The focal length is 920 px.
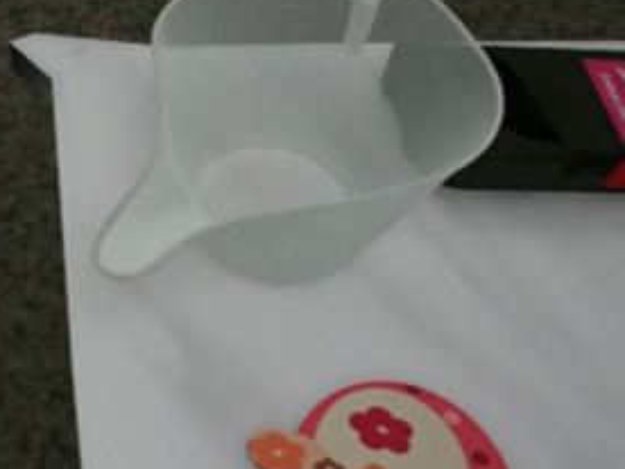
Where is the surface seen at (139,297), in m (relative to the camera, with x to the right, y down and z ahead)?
(-0.098, 0.036, 0.516)

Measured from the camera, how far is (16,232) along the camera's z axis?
1.45 meters

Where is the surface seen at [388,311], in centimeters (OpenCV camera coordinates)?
(4.1, 4.4, 54.6)

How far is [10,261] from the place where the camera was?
1414 millimetres

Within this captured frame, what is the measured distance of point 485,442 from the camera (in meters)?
0.51

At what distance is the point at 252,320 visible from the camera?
52.3cm

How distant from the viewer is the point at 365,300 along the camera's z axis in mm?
547

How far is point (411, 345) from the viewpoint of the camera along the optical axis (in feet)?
1.76

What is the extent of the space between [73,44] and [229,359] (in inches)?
10.16

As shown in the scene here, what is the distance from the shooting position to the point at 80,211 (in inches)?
21.27

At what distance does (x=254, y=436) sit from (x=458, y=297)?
6.07 inches

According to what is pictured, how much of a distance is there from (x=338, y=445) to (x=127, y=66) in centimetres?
29.1

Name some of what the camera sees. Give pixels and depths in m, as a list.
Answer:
- clear measuring jug [254,128]: 0.585 m

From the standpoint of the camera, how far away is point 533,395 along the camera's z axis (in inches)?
21.06
